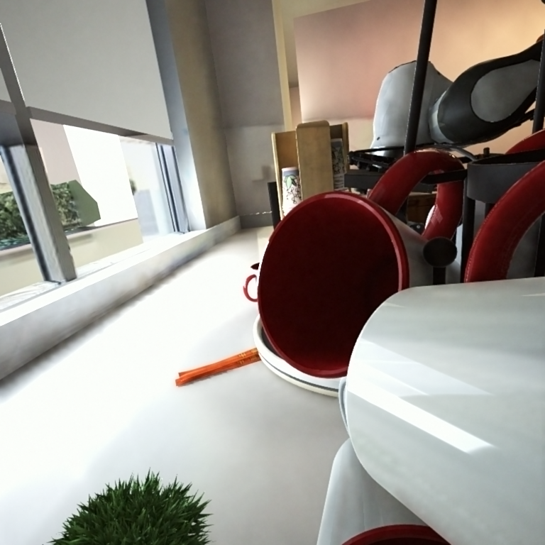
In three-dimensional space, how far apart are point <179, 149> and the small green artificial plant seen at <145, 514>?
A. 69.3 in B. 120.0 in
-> A
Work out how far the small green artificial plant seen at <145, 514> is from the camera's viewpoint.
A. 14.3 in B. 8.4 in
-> B
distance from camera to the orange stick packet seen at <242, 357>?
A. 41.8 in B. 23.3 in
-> B
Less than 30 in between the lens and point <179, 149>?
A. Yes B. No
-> B
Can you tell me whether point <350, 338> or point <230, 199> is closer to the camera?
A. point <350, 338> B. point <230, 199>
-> A
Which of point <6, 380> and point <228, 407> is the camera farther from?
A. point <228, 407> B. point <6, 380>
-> B
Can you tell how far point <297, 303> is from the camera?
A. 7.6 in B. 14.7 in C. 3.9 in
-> A
